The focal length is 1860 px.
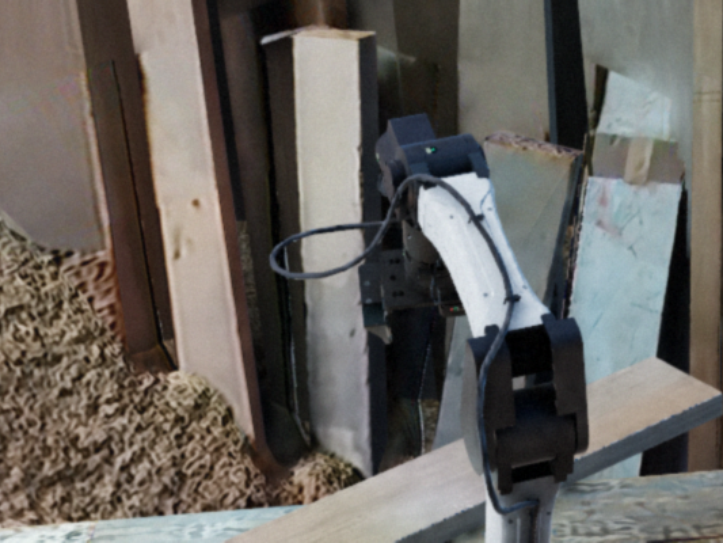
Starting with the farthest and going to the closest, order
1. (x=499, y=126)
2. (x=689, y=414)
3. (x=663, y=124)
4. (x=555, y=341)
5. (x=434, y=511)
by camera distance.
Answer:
(x=499, y=126) > (x=663, y=124) > (x=689, y=414) > (x=434, y=511) > (x=555, y=341)

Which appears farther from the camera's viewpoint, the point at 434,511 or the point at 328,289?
the point at 328,289

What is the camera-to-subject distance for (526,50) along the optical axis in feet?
8.37

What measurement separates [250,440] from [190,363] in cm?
14.1

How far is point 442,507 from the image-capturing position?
204.0 cm

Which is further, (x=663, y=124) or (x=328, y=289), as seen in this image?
(x=328, y=289)

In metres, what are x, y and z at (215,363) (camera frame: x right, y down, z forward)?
(-0.210, 0.131, 2.669)

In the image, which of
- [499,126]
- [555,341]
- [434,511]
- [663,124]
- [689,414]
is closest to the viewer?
[555,341]

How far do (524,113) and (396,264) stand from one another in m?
0.85

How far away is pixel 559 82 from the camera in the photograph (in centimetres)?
319.9

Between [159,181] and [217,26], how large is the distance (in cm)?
59.1

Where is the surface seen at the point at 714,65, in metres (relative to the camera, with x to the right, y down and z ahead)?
(0.439, -0.256, 2.311)

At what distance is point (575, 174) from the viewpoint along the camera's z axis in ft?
8.30

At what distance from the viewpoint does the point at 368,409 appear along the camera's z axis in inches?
104.77

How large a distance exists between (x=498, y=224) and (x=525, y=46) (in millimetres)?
1031

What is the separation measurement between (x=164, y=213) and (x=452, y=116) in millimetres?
431

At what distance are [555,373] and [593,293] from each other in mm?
1023

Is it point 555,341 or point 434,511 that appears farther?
point 434,511

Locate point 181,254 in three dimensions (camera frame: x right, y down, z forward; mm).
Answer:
(-256, -24, 2641)

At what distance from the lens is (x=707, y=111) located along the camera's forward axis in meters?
2.32

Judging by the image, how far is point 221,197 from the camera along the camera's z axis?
2.59 m

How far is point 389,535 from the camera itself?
200.1cm

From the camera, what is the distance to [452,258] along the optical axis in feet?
5.12
